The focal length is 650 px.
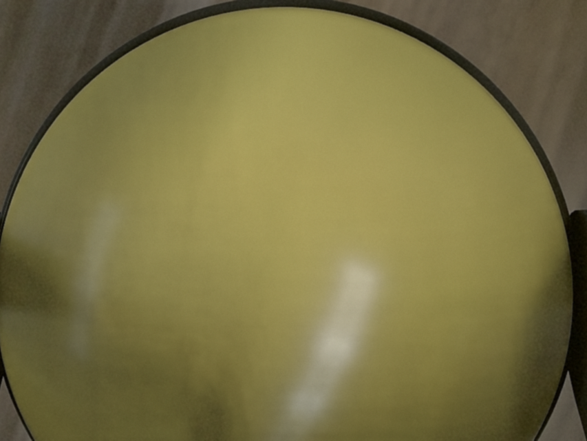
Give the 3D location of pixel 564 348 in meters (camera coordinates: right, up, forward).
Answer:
(0.033, -0.016, 0.080)

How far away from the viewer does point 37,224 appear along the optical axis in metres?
0.078

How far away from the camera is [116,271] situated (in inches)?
2.91

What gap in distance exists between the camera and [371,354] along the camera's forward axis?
7.2 centimetres

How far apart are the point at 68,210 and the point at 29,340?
0.016 metres

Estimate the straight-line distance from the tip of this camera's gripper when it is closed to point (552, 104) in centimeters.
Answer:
11.6

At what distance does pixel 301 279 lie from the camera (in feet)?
0.235

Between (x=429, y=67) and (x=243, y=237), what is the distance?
31mm

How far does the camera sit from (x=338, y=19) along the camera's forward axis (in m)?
0.079

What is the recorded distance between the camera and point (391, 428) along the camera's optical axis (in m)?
0.074

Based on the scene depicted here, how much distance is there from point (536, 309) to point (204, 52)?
5.0 cm

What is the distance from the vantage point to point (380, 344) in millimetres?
72

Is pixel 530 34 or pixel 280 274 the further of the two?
pixel 530 34

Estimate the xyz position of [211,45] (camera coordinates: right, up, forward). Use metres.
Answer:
(-0.010, 0.021, 0.078)

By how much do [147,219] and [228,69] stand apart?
20 millimetres

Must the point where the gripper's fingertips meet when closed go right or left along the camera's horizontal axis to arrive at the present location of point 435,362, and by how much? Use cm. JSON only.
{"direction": "right", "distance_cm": 1.7}

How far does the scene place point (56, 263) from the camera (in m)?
0.076

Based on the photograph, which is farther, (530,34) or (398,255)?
(530,34)

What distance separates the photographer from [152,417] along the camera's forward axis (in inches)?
2.92

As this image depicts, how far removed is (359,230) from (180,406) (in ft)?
0.093

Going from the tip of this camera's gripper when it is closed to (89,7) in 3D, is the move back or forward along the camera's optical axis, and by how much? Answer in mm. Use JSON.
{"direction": "forward", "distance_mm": 86}

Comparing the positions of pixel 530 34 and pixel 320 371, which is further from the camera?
pixel 530 34

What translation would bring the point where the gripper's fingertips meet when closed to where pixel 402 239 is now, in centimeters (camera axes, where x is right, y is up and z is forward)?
(1.3, 0.1, -2.0)

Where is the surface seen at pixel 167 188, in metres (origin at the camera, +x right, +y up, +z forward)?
(-0.014, 0.004, 0.073)

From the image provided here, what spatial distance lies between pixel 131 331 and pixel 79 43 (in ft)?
0.423
